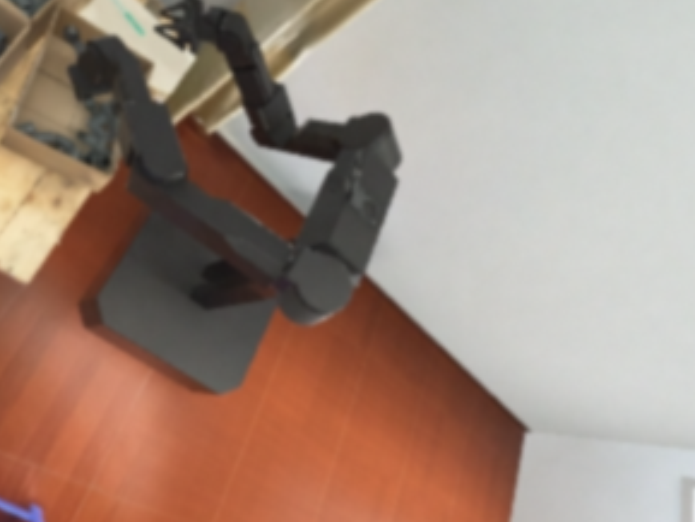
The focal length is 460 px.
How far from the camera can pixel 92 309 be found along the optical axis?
1333 millimetres

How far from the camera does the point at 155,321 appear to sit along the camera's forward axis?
4.649ft

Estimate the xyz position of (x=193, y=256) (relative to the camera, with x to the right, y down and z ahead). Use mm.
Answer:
(-572, -12, 1565)

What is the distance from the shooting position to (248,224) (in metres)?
0.848

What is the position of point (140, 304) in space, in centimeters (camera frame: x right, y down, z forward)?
(-69.2, 14.3, 139.1)

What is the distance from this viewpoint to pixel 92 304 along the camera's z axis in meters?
1.326

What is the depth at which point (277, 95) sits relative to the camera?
4.011 feet

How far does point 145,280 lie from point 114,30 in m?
0.715

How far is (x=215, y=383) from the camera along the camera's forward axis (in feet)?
5.057

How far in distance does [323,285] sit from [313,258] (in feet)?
0.175

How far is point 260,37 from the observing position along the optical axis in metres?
1.352

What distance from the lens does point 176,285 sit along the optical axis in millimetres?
1497

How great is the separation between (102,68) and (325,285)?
629mm

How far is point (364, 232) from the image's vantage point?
962mm

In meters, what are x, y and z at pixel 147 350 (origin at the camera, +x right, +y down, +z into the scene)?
(-0.666, 0.290, 1.382)

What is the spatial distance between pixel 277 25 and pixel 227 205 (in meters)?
0.722

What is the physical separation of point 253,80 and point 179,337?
2.770ft

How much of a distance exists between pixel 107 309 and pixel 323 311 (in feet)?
2.767
